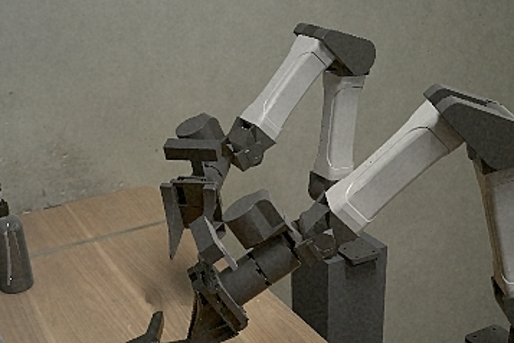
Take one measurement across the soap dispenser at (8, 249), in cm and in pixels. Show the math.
True size ≈ 14.9 cm
Endpoints: (2, 217), (17, 293)
Size in pixels = √((17 − 2)² + (293 − 217)²) = 77 px
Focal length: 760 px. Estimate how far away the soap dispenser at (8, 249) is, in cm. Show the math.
Depth = focal length × true size / size in pixels = 760 × 14.9 / 77 = 147.1 cm
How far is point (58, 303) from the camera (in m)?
1.397
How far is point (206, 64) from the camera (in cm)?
181.9
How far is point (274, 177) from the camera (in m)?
2.029
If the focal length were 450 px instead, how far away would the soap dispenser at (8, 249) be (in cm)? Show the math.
Depth = focal length × true size / size in pixels = 450 × 14.9 / 77 = 87.1 cm
